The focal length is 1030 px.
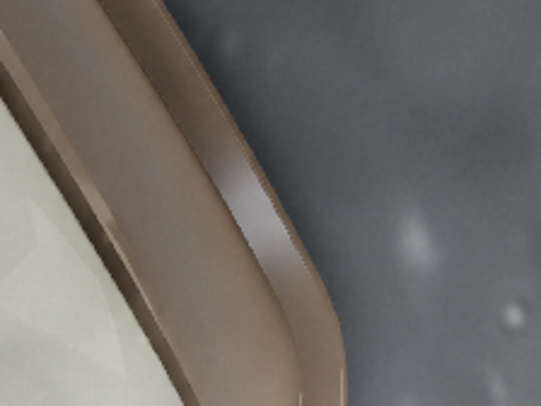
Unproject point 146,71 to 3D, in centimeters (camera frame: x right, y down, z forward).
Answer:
(-2.2, -2.3, 18.4)

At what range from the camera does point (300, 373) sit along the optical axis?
0.654 feet

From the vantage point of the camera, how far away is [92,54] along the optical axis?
0.13 meters

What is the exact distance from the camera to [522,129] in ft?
0.75

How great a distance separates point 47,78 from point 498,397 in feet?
0.52

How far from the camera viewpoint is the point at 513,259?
23.0 centimetres

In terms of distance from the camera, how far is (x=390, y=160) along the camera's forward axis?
0.711ft

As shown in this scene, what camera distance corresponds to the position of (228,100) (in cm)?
20.3

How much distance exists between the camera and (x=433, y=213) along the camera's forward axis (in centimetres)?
22.2

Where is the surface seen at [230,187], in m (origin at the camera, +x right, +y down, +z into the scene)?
(-0.007, -0.003, 0.191)

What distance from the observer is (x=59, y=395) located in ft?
0.37

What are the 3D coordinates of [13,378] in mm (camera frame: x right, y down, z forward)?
(-27, 18, 108)

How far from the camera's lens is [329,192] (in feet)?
0.70
